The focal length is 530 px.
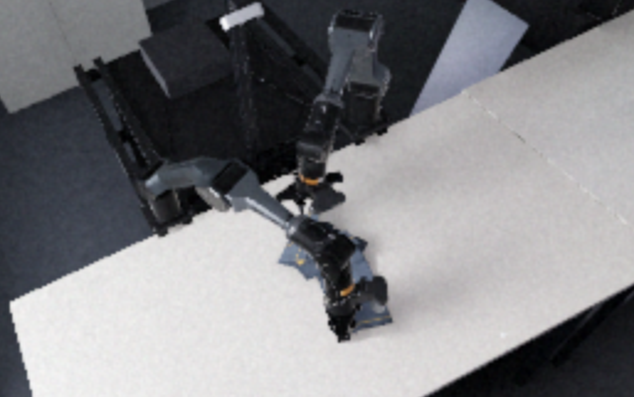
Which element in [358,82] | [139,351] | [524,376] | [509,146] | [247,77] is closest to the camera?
[139,351]

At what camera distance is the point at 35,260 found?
217.4 cm

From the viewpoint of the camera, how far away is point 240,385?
1.077 m

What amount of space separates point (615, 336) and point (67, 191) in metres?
2.337

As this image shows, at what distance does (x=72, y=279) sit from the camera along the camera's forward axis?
1.245 meters

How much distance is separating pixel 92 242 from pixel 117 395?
1.337 metres

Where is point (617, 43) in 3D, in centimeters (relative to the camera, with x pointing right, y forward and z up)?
(83.7, 176.9, 42.8)

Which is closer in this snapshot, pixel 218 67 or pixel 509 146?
pixel 509 146

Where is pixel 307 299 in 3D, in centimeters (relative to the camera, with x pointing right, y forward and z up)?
(-2.9, 121.5, -23.7)

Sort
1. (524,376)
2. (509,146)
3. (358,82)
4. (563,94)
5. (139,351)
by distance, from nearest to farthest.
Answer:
1. (139,351)
2. (358,82)
3. (509,146)
4. (563,94)
5. (524,376)

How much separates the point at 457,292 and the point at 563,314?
0.691 ft

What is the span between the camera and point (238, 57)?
1228mm

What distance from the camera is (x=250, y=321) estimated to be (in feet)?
3.858

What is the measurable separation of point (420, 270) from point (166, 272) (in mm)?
608

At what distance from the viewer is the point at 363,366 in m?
1.113

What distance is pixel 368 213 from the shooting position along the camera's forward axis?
1377 mm

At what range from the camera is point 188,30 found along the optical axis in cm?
179.1

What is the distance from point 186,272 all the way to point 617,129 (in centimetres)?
116.4

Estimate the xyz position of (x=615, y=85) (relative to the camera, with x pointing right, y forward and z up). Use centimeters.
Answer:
(78.5, 165.3, 29.1)

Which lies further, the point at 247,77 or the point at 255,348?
the point at 247,77

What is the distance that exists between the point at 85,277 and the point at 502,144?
1.142 metres

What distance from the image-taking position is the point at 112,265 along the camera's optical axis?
1275 mm

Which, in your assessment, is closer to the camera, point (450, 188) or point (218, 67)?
point (450, 188)
